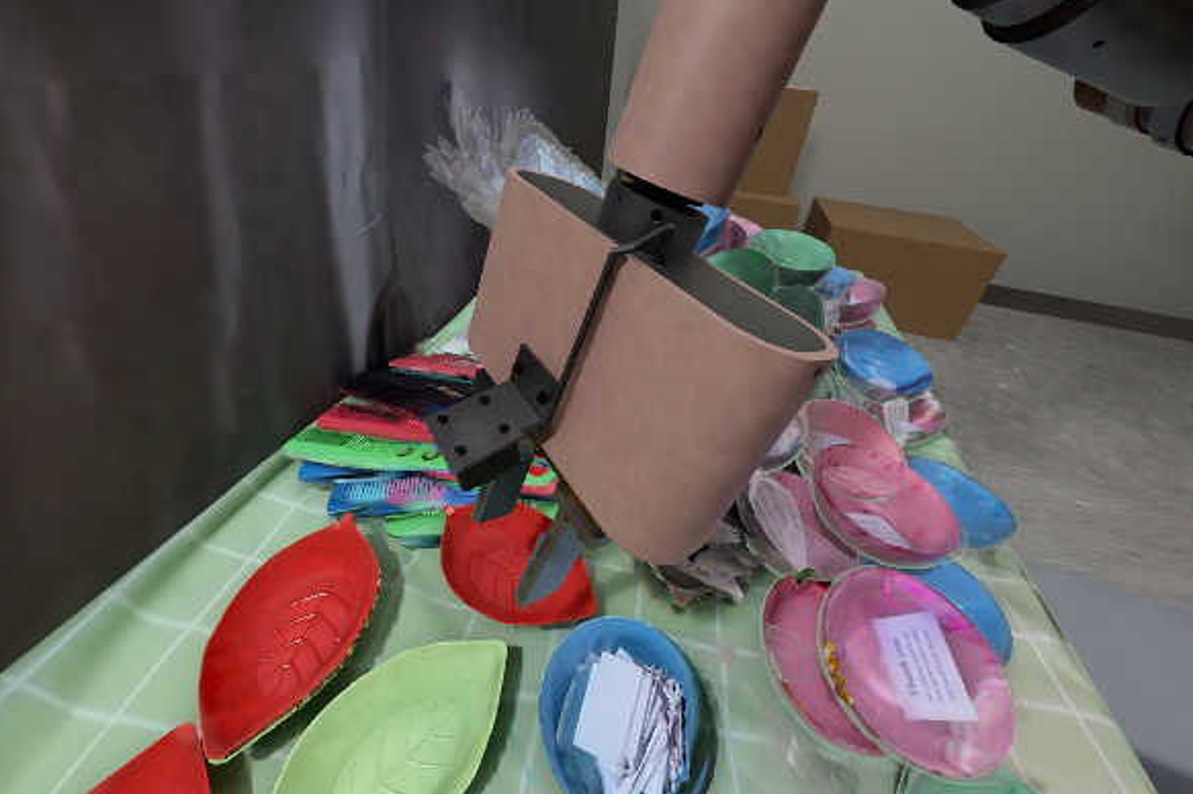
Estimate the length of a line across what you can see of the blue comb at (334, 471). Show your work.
Actual size ≈ 7.4 cm
Edges: (298, 471), (403, 471)
Size in the image = 403 − 298 = 105 px
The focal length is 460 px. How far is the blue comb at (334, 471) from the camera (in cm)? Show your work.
Distance = focal length × actual size ÷ size in the image = 460 × 7.4 ÷ 105 = 32.4 cm
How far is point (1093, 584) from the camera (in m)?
0.690
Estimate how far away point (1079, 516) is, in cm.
90.8
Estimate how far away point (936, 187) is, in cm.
162.1
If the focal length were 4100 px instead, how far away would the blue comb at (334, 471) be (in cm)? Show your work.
Distance = focal length × actual size ÷ size in the image = 4100 × 7.4 ÷ 105 = 289.0 cm
